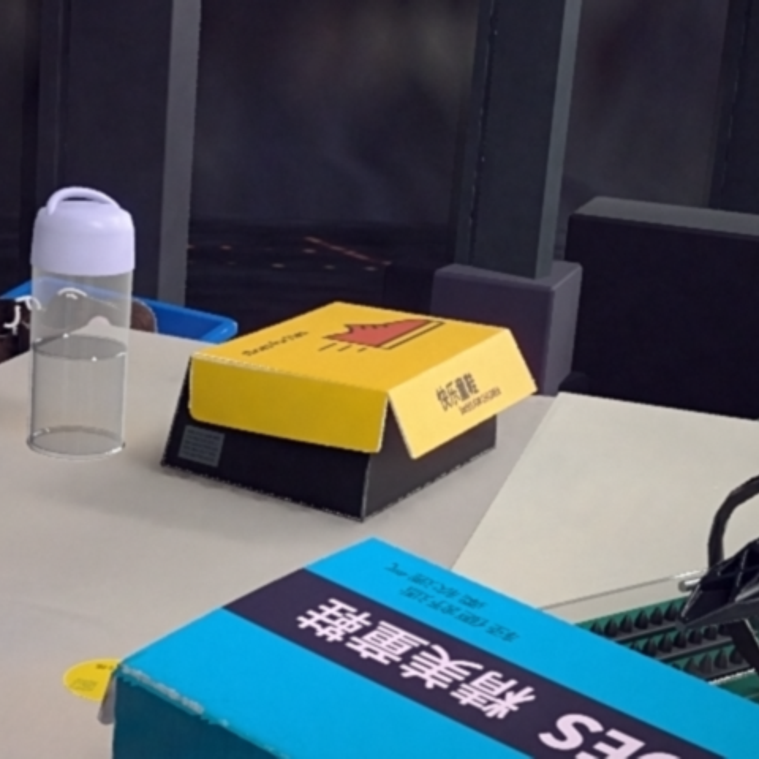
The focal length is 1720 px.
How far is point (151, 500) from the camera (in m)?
1.017
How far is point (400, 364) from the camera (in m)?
1.038
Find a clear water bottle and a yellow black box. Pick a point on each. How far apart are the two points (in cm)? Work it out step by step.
Clear water bottle: pixel (60, 426), depth ≈ 106.4 cm
Yellow black box: pixel (323, 392), depth ≈ 99.3 cm
Difference in the image plane ≈ 16.1 cm
Depth difference = 106.4 - 99.3 = 7.1 cm
Total distance = √(difference in the image plane² + depth difference²) = √(16.1² + 7.1²) = 17.6 cm
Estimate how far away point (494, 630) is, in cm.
59.7
